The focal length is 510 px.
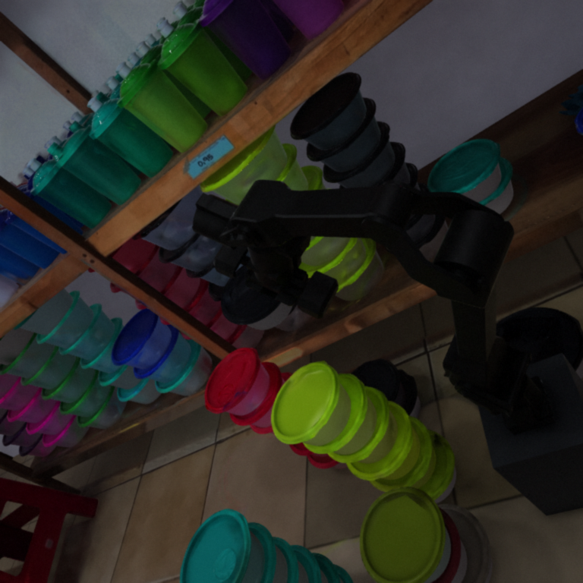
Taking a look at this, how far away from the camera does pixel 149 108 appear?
81.7cm

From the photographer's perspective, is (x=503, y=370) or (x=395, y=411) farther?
(x=395, y=411)

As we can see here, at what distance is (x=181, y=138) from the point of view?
0.857 m

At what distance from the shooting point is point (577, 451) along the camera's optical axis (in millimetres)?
666

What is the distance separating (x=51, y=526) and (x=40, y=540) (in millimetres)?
53

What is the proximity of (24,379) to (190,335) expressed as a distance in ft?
2.178

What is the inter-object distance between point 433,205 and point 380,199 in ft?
0.186

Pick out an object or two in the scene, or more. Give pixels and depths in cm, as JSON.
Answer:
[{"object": "teal lidded tub", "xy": [77, 311], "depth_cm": 134.2}]

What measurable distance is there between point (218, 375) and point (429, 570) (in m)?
0.533

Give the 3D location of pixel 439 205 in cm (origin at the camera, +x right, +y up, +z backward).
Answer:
(14.0, 8.2, -48.1)

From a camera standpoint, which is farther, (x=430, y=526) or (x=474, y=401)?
(x=430, y=526)

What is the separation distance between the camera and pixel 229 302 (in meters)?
0.885

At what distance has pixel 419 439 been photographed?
918 millimetres

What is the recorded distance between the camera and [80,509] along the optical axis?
66.76 inches

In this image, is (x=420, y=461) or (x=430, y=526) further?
(x=420, y=461)

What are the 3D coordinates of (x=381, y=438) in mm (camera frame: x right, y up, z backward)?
(146, -239, -821)

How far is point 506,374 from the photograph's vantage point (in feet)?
2.245

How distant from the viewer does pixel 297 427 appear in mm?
798
